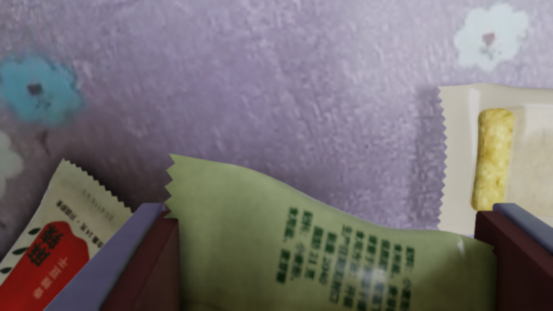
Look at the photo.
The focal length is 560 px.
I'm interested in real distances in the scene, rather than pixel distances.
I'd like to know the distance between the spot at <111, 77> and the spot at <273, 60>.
About 4.7 centimetres.
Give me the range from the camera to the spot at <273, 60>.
About 15.8 centimetres.
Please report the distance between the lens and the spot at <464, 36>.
About 15.8 centimetres.
